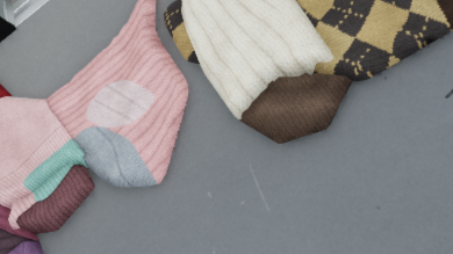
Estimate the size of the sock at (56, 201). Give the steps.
Actual span: about 6.2 cm
Edge pixels: (18, 228), (91, 177)
Span in pixels = sqrt((91 - 18)^2 + (228 - 177)^2) = 89 px
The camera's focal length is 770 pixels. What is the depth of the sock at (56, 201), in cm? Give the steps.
Depth = focal length * actual span / span in pixels = 770 * 6.2 / 89 = 53.6 cm
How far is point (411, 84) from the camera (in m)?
0.40
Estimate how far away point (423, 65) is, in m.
0.40
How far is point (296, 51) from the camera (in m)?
0.44
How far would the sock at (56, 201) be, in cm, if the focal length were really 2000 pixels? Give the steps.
Depth = focal length * actual span / span in pixels = 2000 * 6.2 / 89 = 139.3 cm
